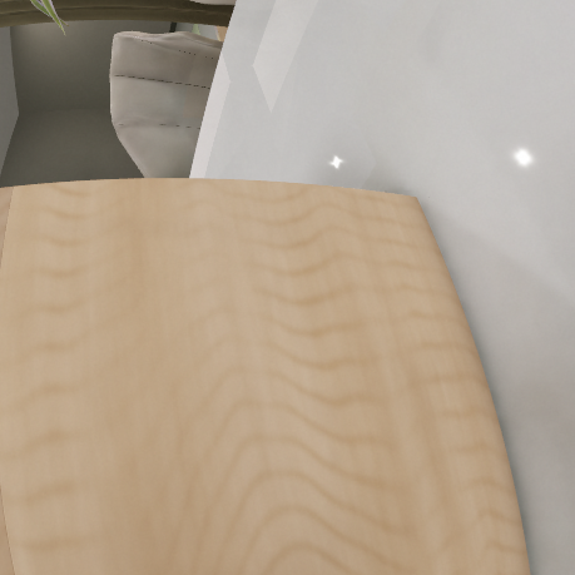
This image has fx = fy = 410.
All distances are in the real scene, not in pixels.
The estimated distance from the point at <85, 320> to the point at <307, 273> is 8.6 cm.
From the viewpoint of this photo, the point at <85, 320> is 12.5 cm away.
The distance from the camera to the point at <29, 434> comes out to 10.1 cm.
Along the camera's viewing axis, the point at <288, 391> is 13.7 cm out.
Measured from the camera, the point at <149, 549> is 9.7 cm away.
